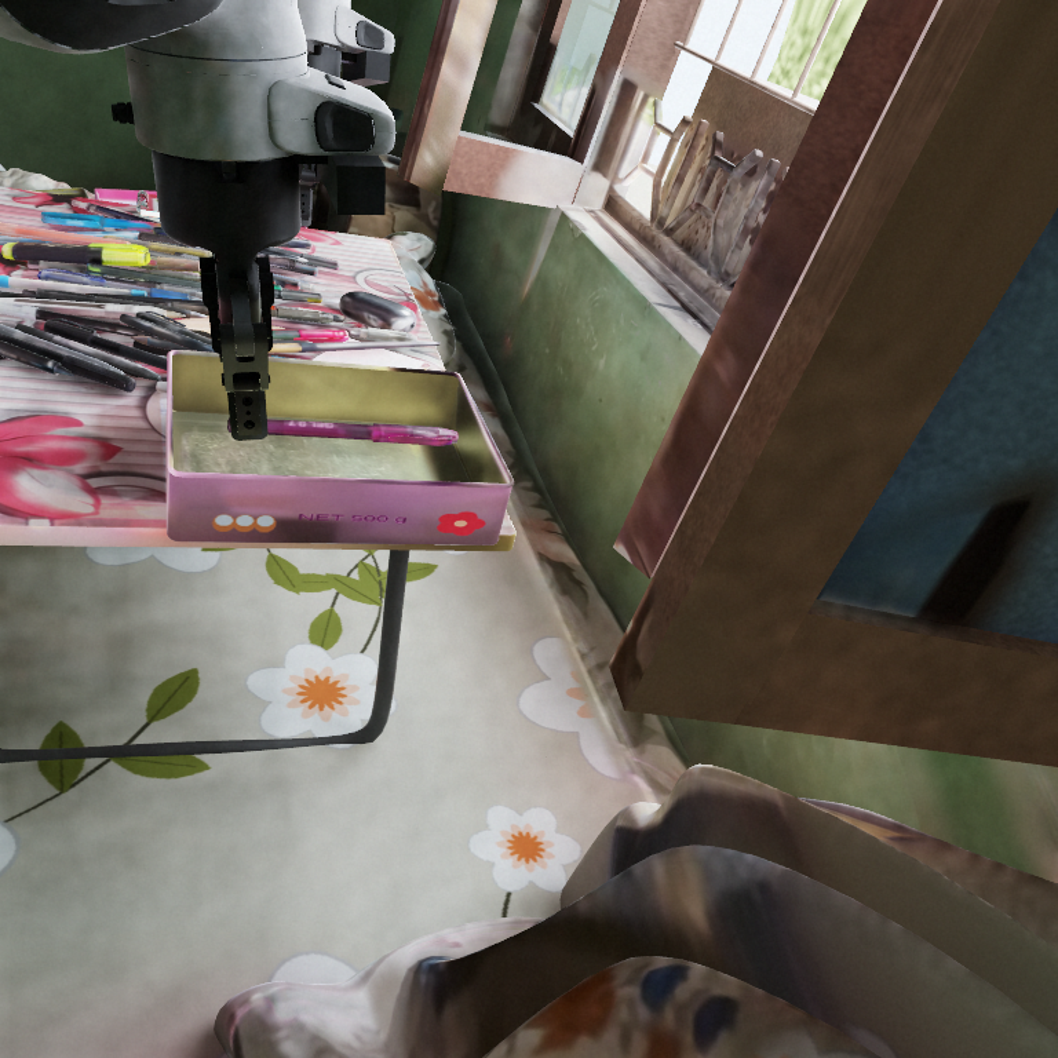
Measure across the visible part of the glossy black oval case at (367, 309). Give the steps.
Real span ≈ 7.5 cm
Edge pixels: (340, 300), (415, 325)
Span in the image = √((415 − 340)² + (325 − 300)²) = 79 px
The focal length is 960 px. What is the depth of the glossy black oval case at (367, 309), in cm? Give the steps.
Depth = focal length × real span / span in the image = 960 × 7.5 / 79 = 91.1 cm
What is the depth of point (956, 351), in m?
0.38
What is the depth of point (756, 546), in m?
0.42
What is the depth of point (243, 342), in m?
0.51
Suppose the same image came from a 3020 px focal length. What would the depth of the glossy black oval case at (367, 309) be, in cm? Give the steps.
Depth = focal length × real span / span in the image = 3020 × 7.5 / 79 = 286.7 cm
